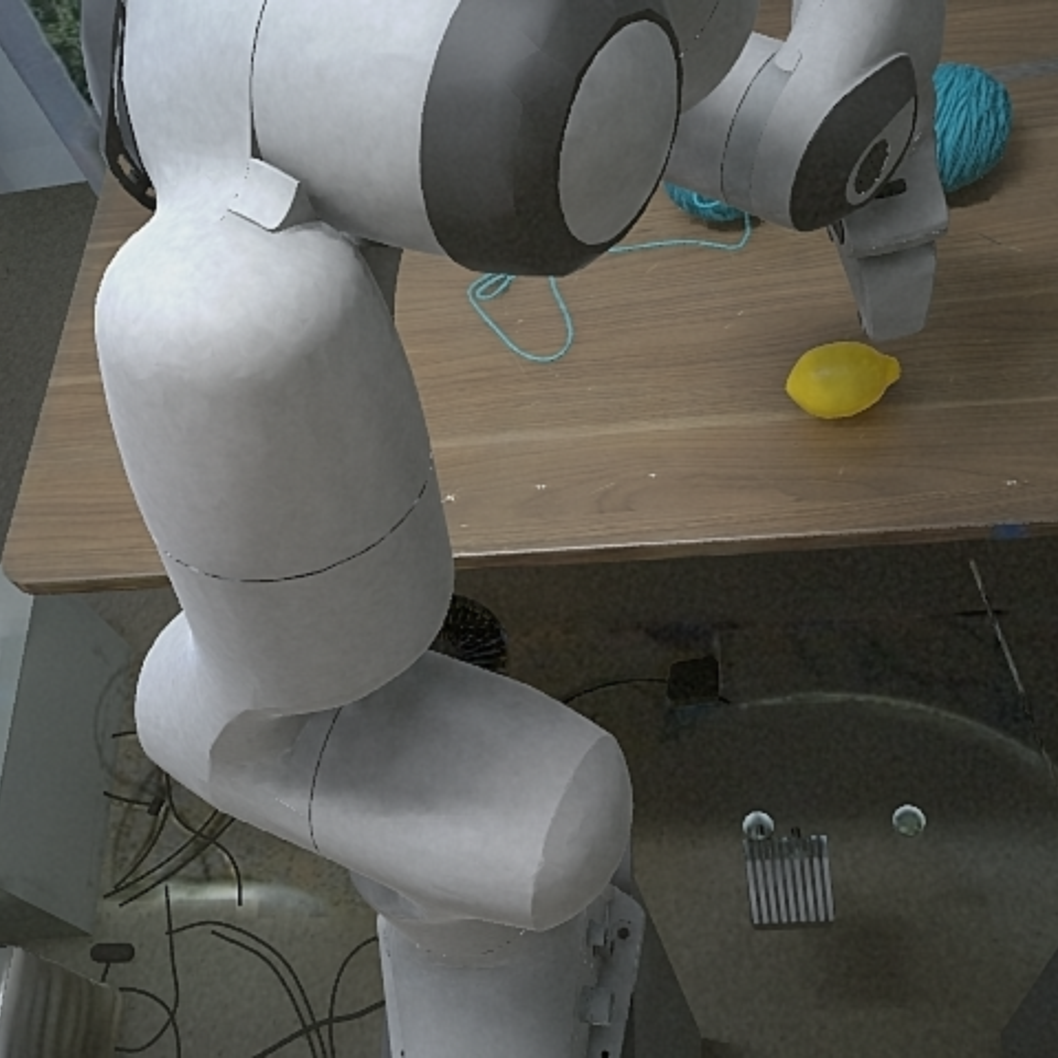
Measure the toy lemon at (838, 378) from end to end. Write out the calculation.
Physical size ≈ 6.9 cm
Edge pixels: (806, 410), (870, 347)
Size in pixels = √((870 − 806)² + (410 − 347)²) = 90 px
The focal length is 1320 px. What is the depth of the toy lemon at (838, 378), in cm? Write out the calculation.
Distance = focal length × physical size ÷ size in pixels = 1320 × 6.9 ÷ 90 = 101.2 cm
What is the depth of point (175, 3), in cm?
42.0
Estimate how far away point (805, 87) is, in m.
0.718
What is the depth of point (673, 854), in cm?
180.0
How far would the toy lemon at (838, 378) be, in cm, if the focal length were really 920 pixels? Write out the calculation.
Distance = focal length × physical size ÷ size in pixels = 920 × 6.9 ÷ 90 = 70.5 cm
